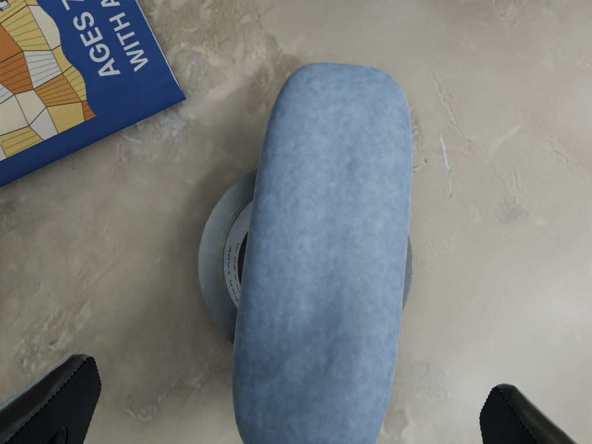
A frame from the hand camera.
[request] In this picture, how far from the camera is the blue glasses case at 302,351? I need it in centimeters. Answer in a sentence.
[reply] The camera's distance to the blue glasses case at 302,351 comes out to 14.9 cm.
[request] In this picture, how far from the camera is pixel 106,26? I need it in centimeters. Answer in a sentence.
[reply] The camera's distance to pixel 106,26 comes out to 23.0 cm.
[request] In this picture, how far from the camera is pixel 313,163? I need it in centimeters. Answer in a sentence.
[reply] The camera's distance to pixel 313,163 comes out to 15.9 cm.
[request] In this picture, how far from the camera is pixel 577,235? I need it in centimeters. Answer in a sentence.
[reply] The camera's distance to pixel 577,235 comes out to 23.6 cm.
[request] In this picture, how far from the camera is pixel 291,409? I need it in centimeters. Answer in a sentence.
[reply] The camera's distance to pixel 291,409 comes out to 14.8 cm.
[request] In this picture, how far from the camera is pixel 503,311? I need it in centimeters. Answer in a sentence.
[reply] The camera's distance to pixel 503,311 comes out to 23.1 cm.
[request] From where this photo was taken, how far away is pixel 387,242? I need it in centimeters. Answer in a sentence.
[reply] The z-distance from the camera to pixel 387,242 is 15.5 cm.
